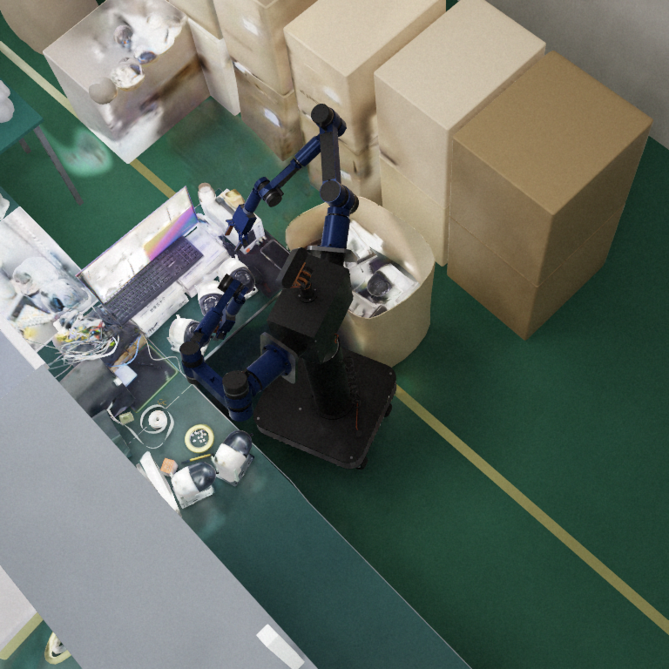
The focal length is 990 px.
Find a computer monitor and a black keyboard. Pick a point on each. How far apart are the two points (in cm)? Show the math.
Computer monitor: at (120, 271), depth ≈ 405.3 cm
Black keyboard: at (156, 271), depth ≈ 415.6 cm
Gap in the image plane ≈ 12.8 cm
Depth gap = 415.6 - 405.3 = 10.3 cm
Total distance = √(gap in the image plane² + depth gap²) = √(12.8² + 10.3²) = 16.4 cm
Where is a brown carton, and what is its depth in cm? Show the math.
Location: (550, 118)
Edges: (473, 234), (615, 93)
Size in the image = √((615 - 473)² + (234 - 93)²) = 200 px
True size ≈ 83.2 cm
Distance = focal length · true size / size in the image = 990 · 83.2 / 200 = 411.8 cm
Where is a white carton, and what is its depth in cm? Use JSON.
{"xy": [219, 253], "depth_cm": 419.1}
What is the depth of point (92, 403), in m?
3.879
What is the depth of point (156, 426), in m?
3.962
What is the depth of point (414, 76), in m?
4.084
